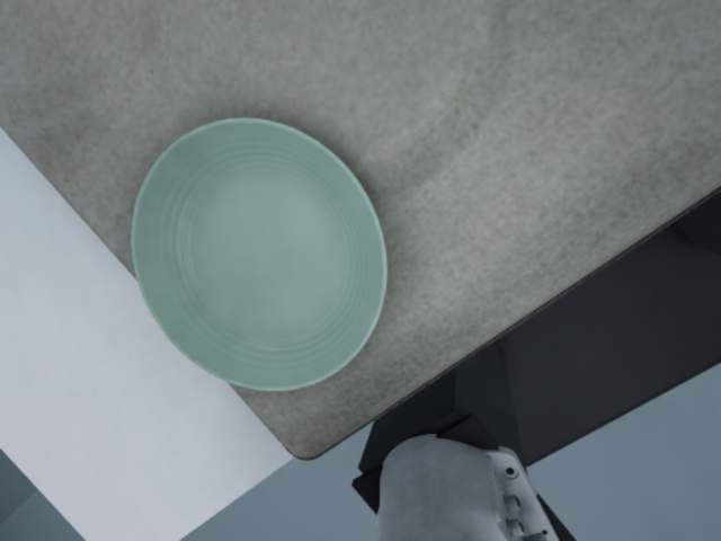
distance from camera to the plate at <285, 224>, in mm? The estimated depth of the plate at <285, 224> from the camera is 313mm.
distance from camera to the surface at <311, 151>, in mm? The estimated depth of the surface at <311, 151> from the camera is 274mm.
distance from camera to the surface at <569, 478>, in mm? The estimated depth of the surface at <569, 478> from the camera is 1168mm.
